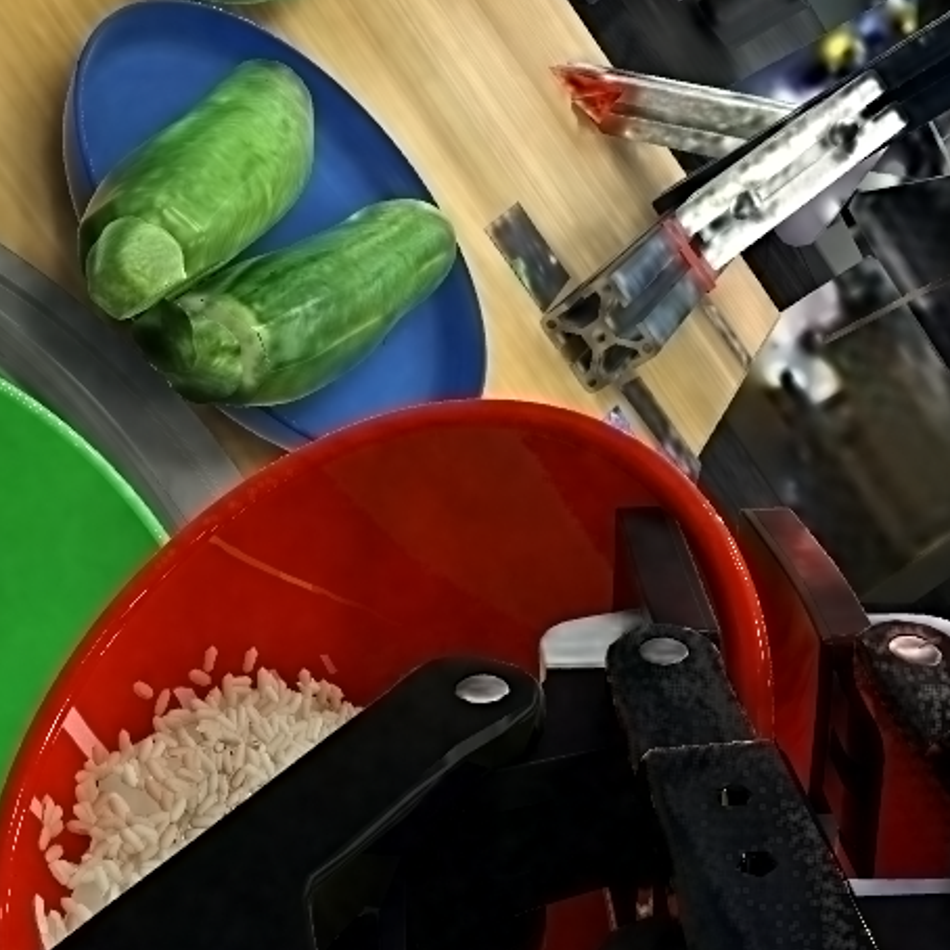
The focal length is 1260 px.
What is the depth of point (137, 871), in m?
0.178
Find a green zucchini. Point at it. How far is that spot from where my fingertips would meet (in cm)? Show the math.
Where the fingertips would meet: pixel (704, 571), depth ≈ 17.0 cm
Green zucchini: pixel (379, 273), depth ≈ 39.6 cm
Ahead = object depth − fingertip depth = 39.6 − 17.0 = 22.6 cm
Right of the fingertips ≈ -6.1 cm
Down from the fingertips ≈ -4.6 cm
Total distance = √(ahead² + right² + down²) = √(22.6² + (-6.1)² + (-4.6)²) = 23.9 cm
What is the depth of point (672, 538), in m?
0.156
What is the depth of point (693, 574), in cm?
14.6
